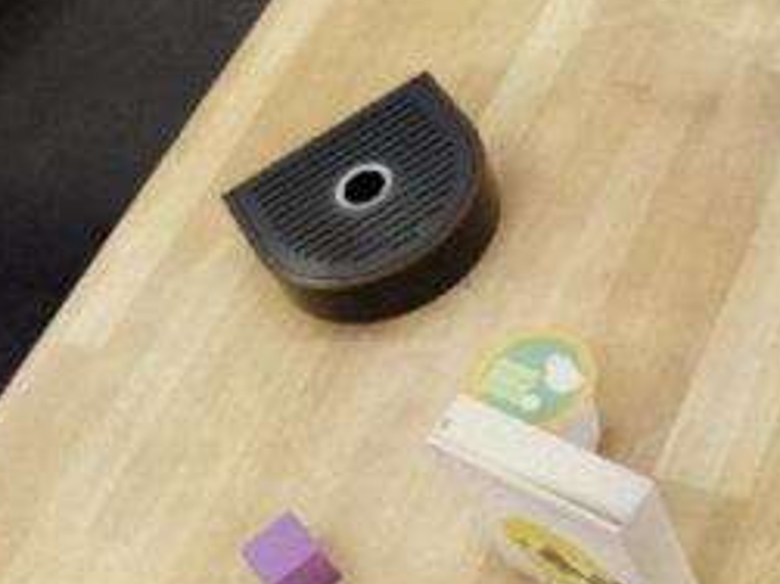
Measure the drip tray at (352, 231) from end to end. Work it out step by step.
Actual size: about 11.5 cm
Edge pixels: (273, 280), (487, 149)
Apparent size = sqrt((487 - 273)^2 + (280 - 149)^2) = 251 px
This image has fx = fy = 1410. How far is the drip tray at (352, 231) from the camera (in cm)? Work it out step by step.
Distance = focal length * actual size / apparent size = 1410 * 11.5 / 251 = 64.6 cm
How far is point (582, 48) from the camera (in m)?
0.724
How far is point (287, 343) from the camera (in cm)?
66.3
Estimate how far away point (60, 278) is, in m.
1.850
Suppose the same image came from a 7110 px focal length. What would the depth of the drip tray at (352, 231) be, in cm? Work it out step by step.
Distance = focal length * actual size / apparent size = 7110 * 11.5 / 251 = 325.8 cm
